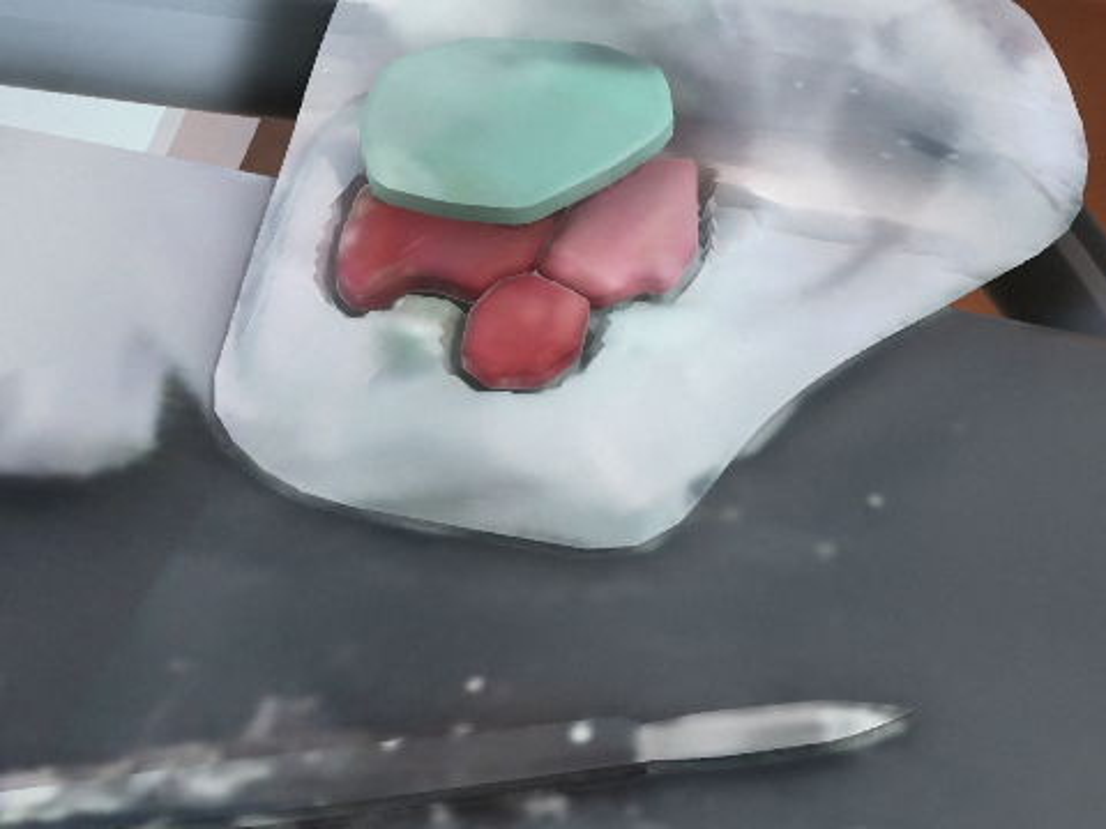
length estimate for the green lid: 6 cm
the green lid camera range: 76 cm
